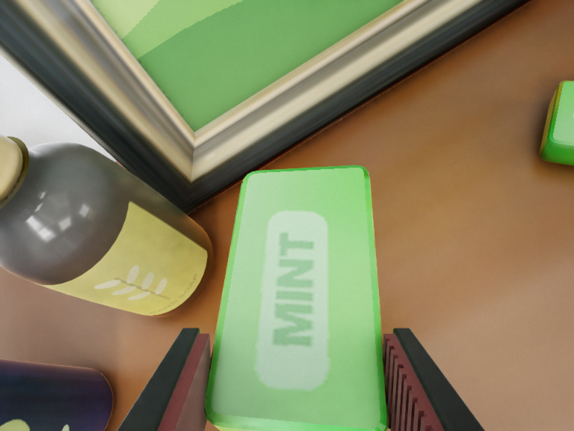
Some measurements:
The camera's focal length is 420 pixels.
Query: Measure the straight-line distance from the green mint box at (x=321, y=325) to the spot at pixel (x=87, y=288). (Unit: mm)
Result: 152 mm
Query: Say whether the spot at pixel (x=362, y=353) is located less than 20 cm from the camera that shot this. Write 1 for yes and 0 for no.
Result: 1
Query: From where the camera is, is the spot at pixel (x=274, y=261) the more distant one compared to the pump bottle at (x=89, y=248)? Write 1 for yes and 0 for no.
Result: 0
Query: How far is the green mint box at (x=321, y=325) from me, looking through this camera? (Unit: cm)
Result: 11.7 cm
